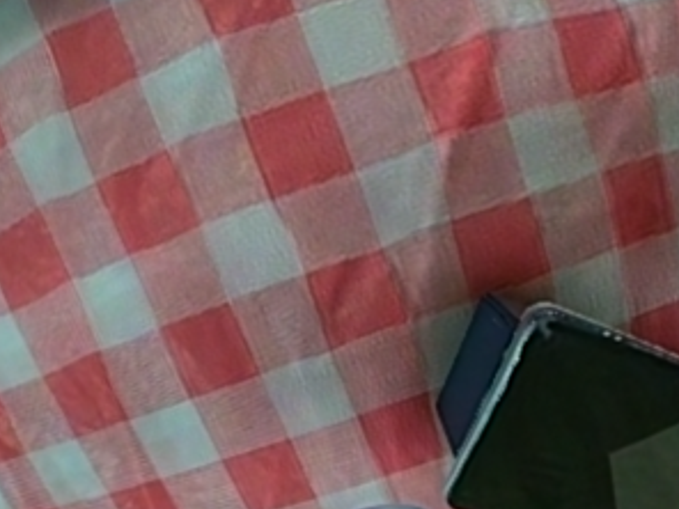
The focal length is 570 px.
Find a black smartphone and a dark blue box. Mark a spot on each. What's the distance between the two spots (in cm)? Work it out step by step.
Black smartphone: pixel (666, 484), depth ~ 18.2 cm
Dark blue box: pixel (469, 393), depth ~ 19.5 cm
Offset in the image plane ~ 8.3 cm
Depth offset = 19.5 - 18.2 = 1.3 cm
Total distance = sqrt(offset in the image plane**2 + depth offset**2) = sqrt(8.3**2 + 1.3**2) = 8.4 cm
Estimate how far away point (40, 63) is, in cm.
18.4
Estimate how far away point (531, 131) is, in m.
0.19
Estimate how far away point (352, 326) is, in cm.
21.7
